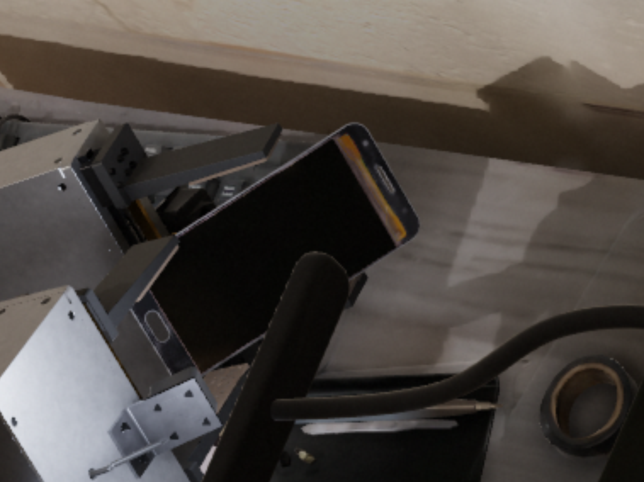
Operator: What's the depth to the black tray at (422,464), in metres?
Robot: 2.1
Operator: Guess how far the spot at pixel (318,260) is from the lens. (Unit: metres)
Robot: 1.8
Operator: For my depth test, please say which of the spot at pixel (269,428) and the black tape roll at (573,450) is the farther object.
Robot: black tape roll at (573,450)
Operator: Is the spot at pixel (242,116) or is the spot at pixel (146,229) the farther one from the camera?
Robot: spot at pixel (242,116)
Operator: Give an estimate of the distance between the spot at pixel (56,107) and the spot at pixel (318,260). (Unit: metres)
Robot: 0.6
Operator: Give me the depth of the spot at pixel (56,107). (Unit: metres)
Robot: 2.4
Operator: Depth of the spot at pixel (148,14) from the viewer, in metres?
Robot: 2.5
